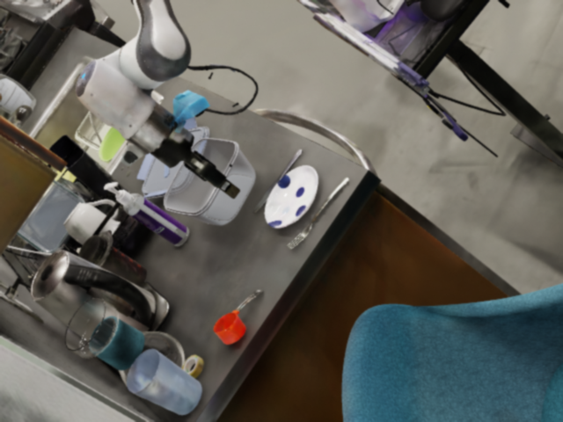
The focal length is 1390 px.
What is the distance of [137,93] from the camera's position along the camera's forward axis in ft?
8.09

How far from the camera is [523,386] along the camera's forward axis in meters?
2.58

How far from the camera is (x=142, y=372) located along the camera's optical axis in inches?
101.61

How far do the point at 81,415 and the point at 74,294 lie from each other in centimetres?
34.9

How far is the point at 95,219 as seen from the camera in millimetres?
2952

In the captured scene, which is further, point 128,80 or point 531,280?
point 531,280

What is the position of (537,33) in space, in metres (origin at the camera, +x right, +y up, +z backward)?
(0.716, 0.495, -3.875)

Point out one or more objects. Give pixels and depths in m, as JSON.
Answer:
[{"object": "polka dot plate", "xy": [298, 185], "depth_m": 2.702}, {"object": "white mug", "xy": [85, 217], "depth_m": 2.946}, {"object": "purple pump bottle", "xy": [170, 233], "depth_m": 2.878}, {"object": "blue plastic cup", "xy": [150, 364], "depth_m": 2.582}]

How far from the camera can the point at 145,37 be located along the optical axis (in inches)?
95.13

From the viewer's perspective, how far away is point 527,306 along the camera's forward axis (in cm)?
255.2

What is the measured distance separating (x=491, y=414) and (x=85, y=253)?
35.91 inches

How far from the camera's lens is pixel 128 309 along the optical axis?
2.75 meters

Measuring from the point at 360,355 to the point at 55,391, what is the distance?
1.748 ft

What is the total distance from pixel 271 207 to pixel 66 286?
426 millimetres

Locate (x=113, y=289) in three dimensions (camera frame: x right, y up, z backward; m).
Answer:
(-0.323, -0.151, -2.661)

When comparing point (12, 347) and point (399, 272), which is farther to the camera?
point (399, 272)

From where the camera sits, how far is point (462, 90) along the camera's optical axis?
13.076 ft

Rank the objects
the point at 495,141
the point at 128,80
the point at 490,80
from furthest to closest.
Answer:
the point at 495,141 > the point at 490,80 > the point at 128,80
